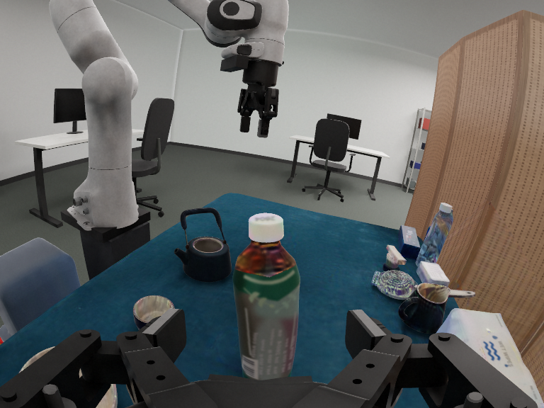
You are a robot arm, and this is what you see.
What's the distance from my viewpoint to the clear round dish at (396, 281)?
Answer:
494 millimeters
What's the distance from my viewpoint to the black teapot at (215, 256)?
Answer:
466 millimeters
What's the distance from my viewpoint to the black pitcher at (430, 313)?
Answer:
381 millimeters
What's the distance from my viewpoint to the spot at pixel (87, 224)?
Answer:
533 millimeters
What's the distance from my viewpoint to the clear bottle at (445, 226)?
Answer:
566 millimeters
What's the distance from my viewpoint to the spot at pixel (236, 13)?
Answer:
432 millimeters
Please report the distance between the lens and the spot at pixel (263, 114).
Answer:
522 millimeters
